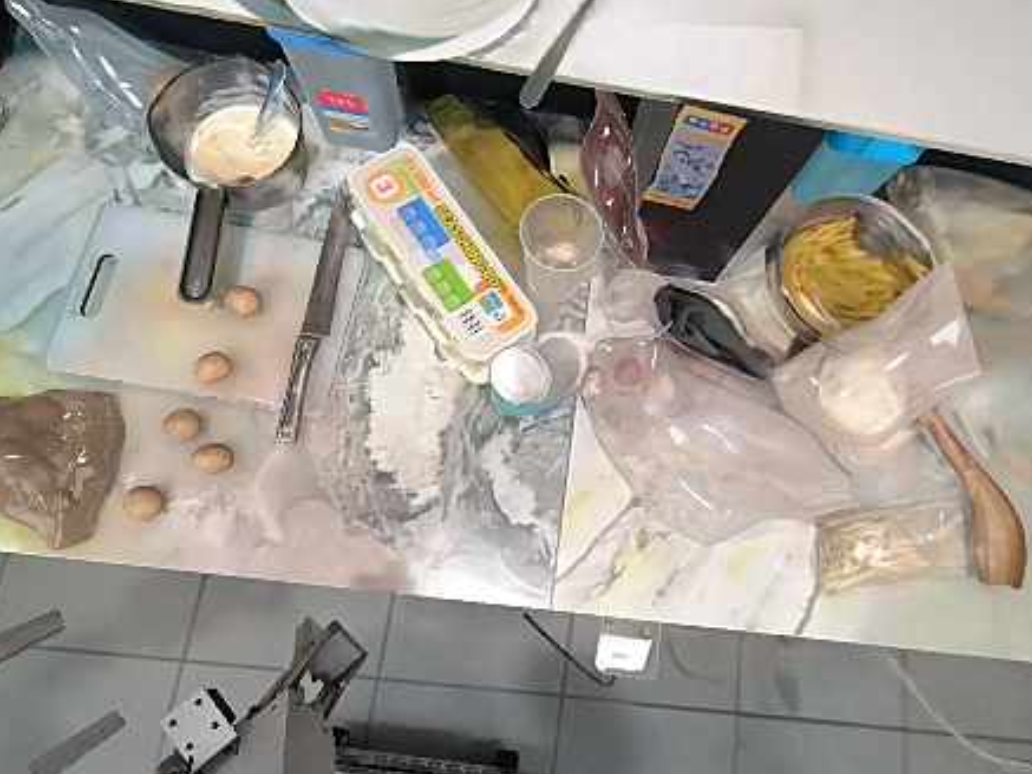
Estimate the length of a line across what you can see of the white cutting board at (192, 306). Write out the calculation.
Physical size ≈ 24.1 cm
Edge pixels: (76, 284), (301, 328)
Size in pixels = √((301 - 76)² + (328 - 284)²) = 229 px
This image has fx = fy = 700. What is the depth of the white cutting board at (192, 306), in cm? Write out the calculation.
Distance = focal length · physical size / size in pixels = 700 · 24.1 / 229 = 73.7 cm
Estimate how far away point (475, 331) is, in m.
0.71
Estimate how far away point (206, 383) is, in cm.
72.9
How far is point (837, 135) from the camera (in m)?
0.76
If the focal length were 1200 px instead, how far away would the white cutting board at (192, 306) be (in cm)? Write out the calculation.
Distance = focal length · physical size / size in pixels = 1200 · 24.1 / 229 = 126.3 cm
